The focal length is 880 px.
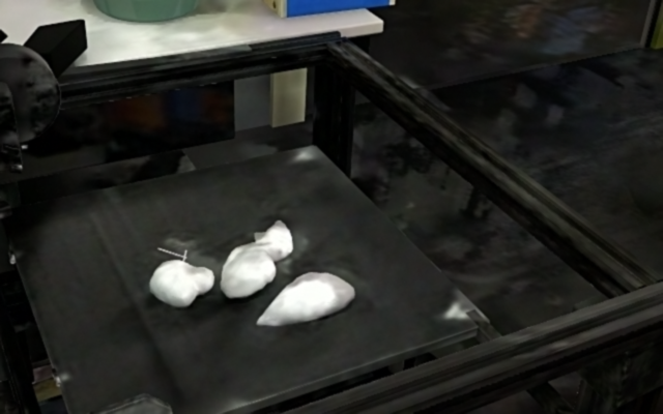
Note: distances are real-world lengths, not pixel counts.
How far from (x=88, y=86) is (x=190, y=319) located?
0.759 feet

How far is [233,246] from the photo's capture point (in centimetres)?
56.3

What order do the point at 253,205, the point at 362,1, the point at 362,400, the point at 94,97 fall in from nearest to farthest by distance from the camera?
the point at 362,400
the point at 253,205
the point at 94,97
the point at 362,1

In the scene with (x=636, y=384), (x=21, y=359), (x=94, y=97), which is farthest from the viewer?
(x=94, y=97)

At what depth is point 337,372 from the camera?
0.47 metres

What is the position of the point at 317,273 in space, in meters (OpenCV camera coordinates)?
(-0.008, 0.040, 0.522)

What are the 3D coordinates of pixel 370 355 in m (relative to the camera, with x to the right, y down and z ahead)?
(0.021, 0.082, 0.483)

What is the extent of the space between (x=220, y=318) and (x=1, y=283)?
179mm

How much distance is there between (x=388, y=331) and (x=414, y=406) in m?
0.12

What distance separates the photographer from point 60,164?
37.38 inches

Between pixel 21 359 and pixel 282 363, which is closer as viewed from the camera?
pixel 21 359

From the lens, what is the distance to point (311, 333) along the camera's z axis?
0.50 meters

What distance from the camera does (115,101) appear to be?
943 millimetres

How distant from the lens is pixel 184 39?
0.73 m

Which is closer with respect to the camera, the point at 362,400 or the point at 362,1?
the point at 362,400

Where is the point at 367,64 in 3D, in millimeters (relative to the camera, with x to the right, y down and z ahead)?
(28, -113, 698)

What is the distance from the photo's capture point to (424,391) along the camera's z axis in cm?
38.8

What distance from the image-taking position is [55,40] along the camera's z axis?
635 millimetres

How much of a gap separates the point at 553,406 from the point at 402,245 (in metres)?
0.16

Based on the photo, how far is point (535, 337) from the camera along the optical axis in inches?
16.70

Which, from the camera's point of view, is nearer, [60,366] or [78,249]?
[60,366]

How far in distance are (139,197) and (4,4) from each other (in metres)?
0.29

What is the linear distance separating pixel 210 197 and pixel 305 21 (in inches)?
9.30
